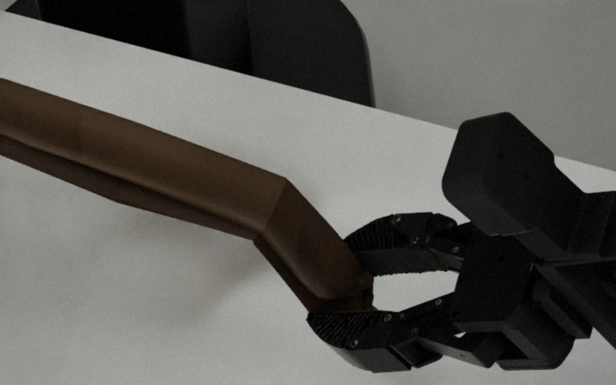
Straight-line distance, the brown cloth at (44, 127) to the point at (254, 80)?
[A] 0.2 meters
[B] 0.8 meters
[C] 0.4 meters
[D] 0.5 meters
C
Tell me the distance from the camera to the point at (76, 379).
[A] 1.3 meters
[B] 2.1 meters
A
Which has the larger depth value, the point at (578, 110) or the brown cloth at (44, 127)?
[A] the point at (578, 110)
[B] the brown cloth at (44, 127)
A
